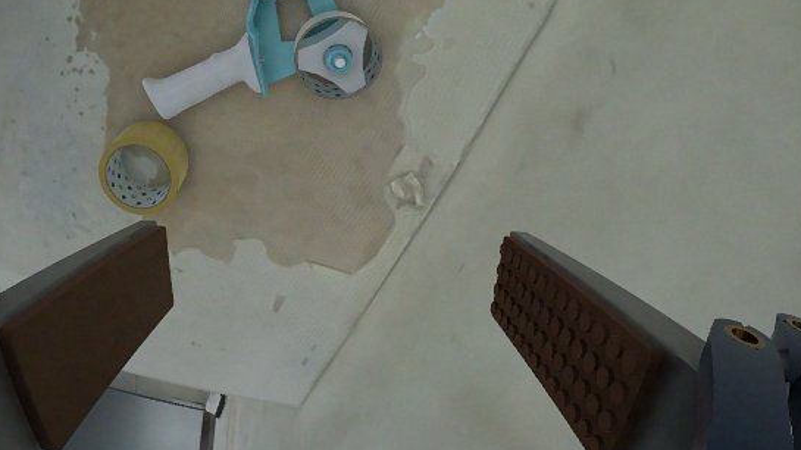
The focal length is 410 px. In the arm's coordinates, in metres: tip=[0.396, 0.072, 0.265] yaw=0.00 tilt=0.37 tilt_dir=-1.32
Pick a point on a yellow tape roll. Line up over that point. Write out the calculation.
Yellow tape roll: at (153, 203)
Where the gripper would land: (309, 49)
Offset right in the picture ≈ -0.177 m
Offset up in the picture ≈ -0.160 m
Picture right, in the arm's axes = (cos(yaw), sin(yaw)) = (cos(0.00), sin(0.00)) = (1.000, 0.000)
Picture up, in the arm's axes = (-sin(yaw), cos(yaw)) = (0.000, 1.000)
Move = offset right * picture right + offset up * picture up = -0.177 * (1.000, 0.000) + (-0.160) * (0.000, 1.000) = (-0.177, -0.160) m
Target = tip + move = (0.396, 0.072) + (-0.177, -0.160) = (0.219, -0.088) m
Distance to move = sqrt((-0.177)^2 + (-0.160)^2) = 0.239 m
Already lined up (within 0.02 m)? 0.239 >= 0.02, so no
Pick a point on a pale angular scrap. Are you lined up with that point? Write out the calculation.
Pale angular scrap: at (413, 193)
Where the gripper would land: (309, 49)
Offset right in the picture ≈ 0.126 m
Offset up in the picture ≈ -0.176 m
Picture right, in the arm's axes = (cos(yaw), sin(yaw)) = (cos(0.00), sin(0.00)) = (1.000, 0.000)
Picture up, in the arm's axes = (-sin(yaw), cos(yaw)) = (0.000, 1.000)
Move = offset right * picture right + offset up * picture up = 0.126 * (1.000, 0.000) + (-0.176) * (0.000, 1.000) = (0.126, -0.176) m
Target = tip + move = (0.396, 0.072) + (0.126, -0.176) = (0.522, -0.104) m
Distance to move = sqrt(0.126^2 + (-0.176)^2) = 0.216 m
Lined up (within 0.02 m)? 0.216 >= 0.02, so no
